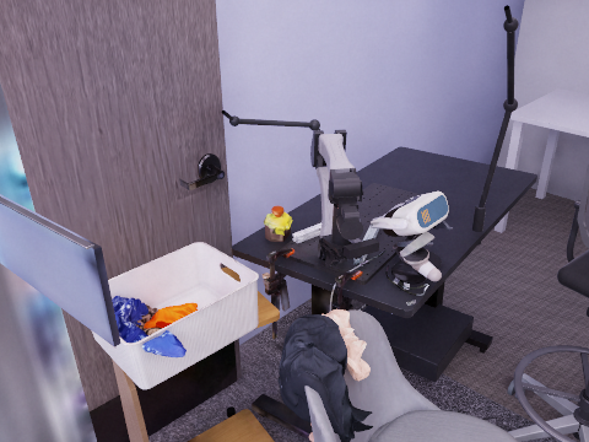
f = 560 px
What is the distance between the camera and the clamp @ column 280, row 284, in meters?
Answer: 1.69
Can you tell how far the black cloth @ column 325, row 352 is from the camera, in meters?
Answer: 1.23
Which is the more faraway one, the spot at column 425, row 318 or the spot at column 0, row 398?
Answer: spot at column 425, row 318
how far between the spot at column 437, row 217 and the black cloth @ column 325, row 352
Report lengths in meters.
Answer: 0.52
